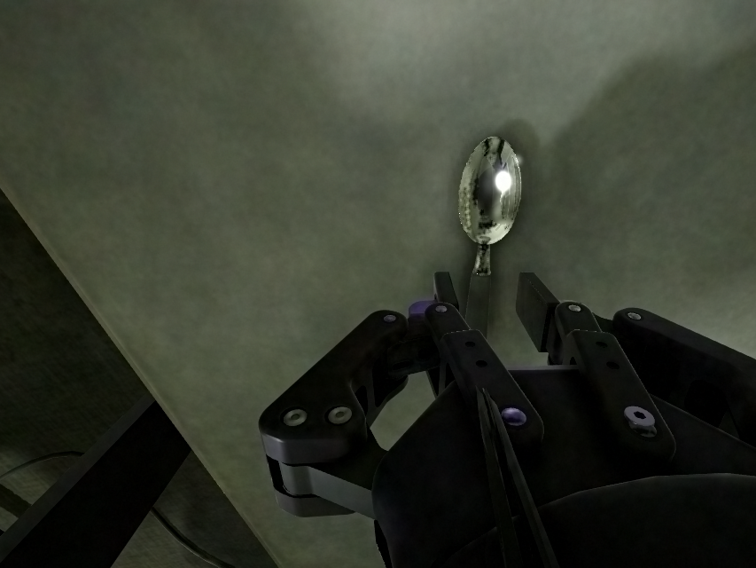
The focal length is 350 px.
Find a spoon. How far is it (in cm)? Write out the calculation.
Position in the image: (481, 220)
Endpoints: (465, 317), (501, 137)
Size in pixels = √((501 - 465)² + (317 - 137)²) = 184 px
True size ≈ 9.4 cm
Distance = focal length · true size / size in pixels = 350 · 9.4 / 184 = 17.9 cm
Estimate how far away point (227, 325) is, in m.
0.21
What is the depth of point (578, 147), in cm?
16.9
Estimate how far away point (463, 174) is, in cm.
16.6
